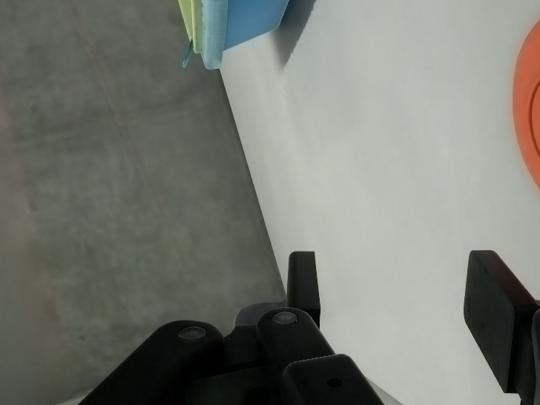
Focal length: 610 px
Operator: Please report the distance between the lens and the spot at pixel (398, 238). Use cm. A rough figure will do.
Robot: 52
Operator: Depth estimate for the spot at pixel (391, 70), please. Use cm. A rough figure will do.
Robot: 44
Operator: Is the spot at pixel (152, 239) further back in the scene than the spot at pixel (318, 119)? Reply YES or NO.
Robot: YES
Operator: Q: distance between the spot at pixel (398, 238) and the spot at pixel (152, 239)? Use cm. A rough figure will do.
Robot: 97
